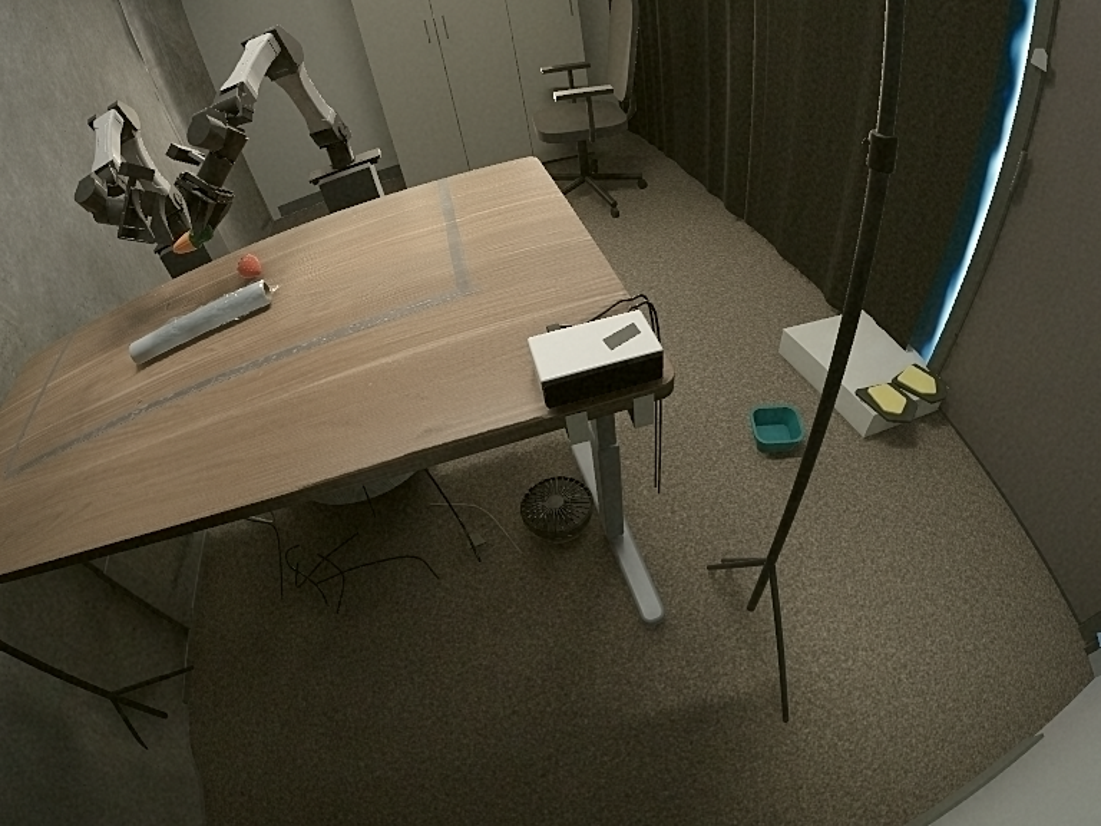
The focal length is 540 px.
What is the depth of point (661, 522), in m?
1.488
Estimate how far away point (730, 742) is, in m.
1.065
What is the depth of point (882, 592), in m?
1.225
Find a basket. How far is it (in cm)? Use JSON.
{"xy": [770, 420], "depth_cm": 163.5}
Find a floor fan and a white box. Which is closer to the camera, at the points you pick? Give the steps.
Floor fan: at (551, 502), depth ≈ 148.2 cm
White box: at (591, 349), depth ≈ 58.0 cm
Comparison: 58.0 < 148.2
Closer: white box
